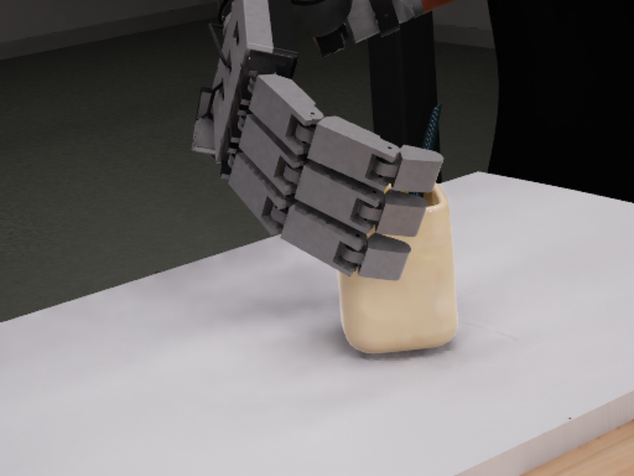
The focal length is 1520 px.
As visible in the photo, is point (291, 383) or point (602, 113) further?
point (602, 113)

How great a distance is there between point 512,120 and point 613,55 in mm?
278

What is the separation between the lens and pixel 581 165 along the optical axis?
8.397ft

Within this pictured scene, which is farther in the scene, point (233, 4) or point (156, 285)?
point (156, 285)

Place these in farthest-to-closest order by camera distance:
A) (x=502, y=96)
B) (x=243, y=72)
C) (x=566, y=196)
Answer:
1. (x=502, y=96)
2. (x=566, y=196)
3. (x=243, y=72)

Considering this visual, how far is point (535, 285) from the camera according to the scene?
1.237m

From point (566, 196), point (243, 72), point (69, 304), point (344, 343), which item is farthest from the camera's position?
point (566, 196)

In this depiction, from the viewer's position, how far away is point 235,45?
111.9 centimetres

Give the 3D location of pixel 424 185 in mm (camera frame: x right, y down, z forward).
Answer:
(70, -35, 1000)

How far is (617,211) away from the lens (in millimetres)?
1414

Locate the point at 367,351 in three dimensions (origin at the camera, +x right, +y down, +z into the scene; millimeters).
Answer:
(37, 83, 1113)

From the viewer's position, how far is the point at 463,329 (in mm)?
1157

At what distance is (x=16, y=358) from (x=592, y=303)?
0.450 metres

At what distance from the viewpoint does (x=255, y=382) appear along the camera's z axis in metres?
1.091

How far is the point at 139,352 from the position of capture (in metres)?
1.169

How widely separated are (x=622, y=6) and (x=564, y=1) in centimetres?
12.0

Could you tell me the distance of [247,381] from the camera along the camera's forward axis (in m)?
1.095

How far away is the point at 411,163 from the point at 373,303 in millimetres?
146

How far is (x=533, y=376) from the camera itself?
3.473ft

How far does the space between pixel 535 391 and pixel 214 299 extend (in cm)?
33.9

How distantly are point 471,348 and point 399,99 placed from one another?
4.740 feet

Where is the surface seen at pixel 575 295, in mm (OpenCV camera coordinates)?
(205, 46, 1206)
